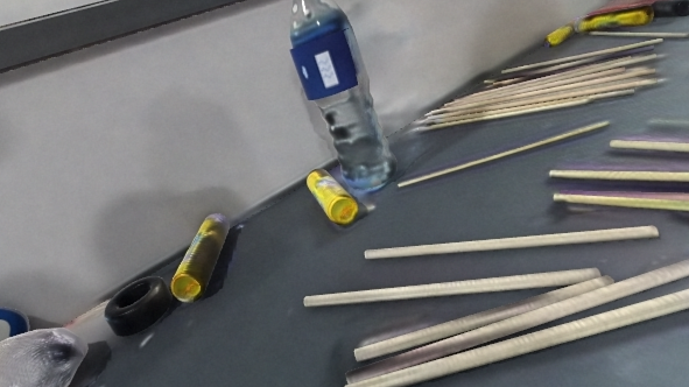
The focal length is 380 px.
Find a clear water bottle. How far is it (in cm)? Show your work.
Position in the image: (332, 63)
Endpoints: (306, 97), (368, 76)
Span in pixels = sqrt((368 - 306)**2 + (97 - 76)**2) = 65 px
Physical span ~ 6.4 cm
Depth = focal length * physical span / span in pixels = 380 * 6.4 / 65 = 37.4 cm
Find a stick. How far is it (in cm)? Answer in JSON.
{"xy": [579, 328], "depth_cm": 17.1}
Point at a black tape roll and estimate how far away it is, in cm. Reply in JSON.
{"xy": [153, 297], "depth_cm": 30.7}
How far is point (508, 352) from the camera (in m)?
0.174
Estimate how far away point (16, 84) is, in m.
0.345
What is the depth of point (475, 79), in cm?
63.4
